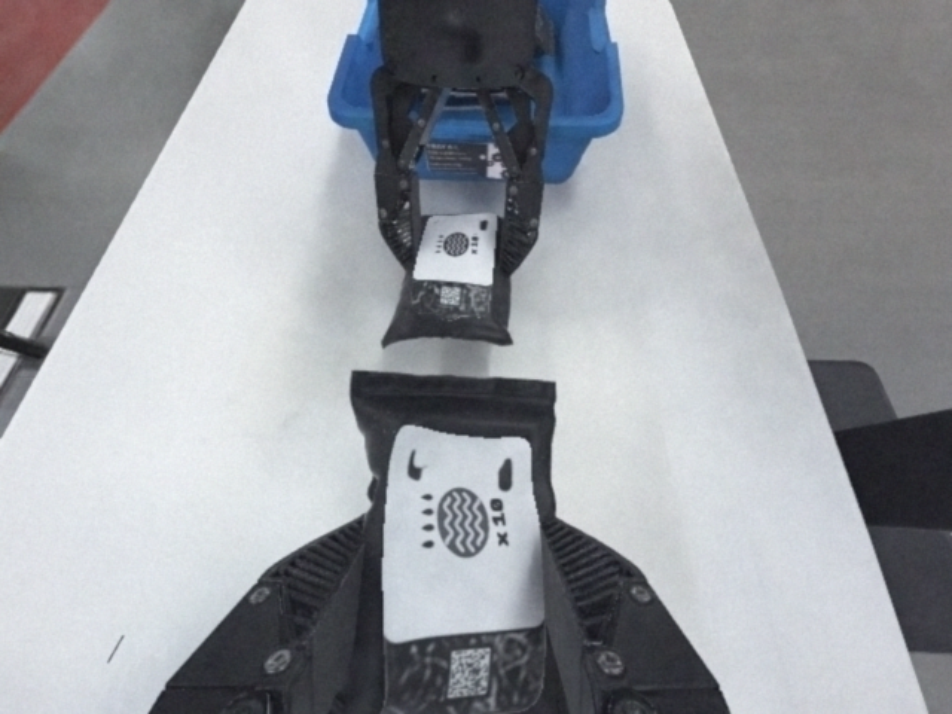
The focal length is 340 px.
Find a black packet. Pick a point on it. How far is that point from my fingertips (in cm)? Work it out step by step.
Where the fingertips would meet: at (459, 531), depth ≈ 14.2 cm
Black packet: at (470, 296), depth ≈ 23.3 cm
Ahead = object depth − fingertip depth = 23.3 − 14.2 = 9.1 cm
Right of the fingertips ≈ 0.3 cm
Down from the fingertips ≈ -11.3 cm
Distance = √(ahead² + right² + down²) = √(9.1² + 0.3² + (-11.3)²) = 14.5 cm
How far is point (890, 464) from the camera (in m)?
0.499
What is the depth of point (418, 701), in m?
0.097
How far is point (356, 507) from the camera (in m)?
0.231
